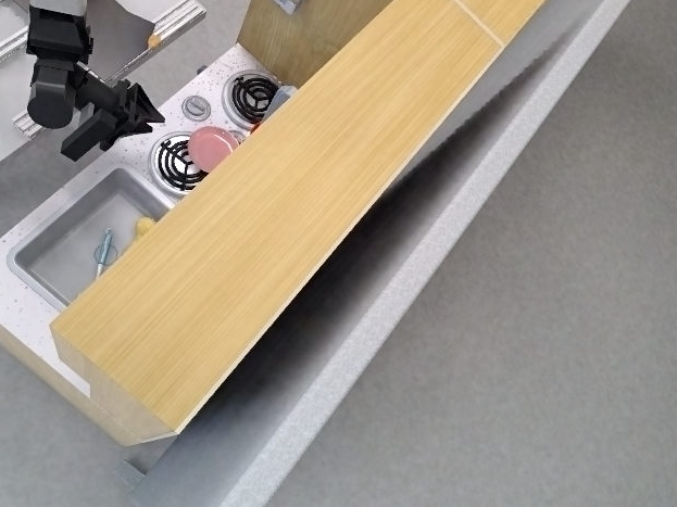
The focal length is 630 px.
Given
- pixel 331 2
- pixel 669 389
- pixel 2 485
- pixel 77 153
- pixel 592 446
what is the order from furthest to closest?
pixel 669 389 > pixel 592 446 > pixel 2 485 > pixel 331 2 > pixel 77 153

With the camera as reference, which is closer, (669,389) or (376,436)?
(376,436)

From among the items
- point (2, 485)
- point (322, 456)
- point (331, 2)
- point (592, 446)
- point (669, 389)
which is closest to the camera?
point (331, 2)

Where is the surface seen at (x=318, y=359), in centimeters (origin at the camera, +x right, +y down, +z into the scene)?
(-2.4, 13.1, 77.5)

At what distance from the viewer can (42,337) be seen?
100.0 cm

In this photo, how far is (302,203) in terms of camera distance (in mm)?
723

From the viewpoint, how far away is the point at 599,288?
2.230 meters

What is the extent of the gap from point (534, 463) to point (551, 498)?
0.385ft

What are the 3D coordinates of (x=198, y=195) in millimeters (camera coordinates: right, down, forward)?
(-151, -62, 681)

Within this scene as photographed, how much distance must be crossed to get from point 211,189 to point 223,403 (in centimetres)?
70.6

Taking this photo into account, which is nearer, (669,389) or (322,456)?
(322,456)

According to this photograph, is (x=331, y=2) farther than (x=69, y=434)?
No

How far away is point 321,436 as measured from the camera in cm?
172.4

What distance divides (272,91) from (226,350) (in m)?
0.743

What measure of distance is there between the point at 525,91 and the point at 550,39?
13.91 inches

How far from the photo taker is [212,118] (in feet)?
3.979

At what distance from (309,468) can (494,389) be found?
0.648m

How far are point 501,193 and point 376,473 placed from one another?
104.6cm

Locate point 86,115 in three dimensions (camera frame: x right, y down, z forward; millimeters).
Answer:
(-368, -202, 925)

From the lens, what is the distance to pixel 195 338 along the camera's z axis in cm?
63.7

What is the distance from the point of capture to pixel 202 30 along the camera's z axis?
6.425ft

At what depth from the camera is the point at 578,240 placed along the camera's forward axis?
226.0 centimetres

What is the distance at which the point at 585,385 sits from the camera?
2086 mm
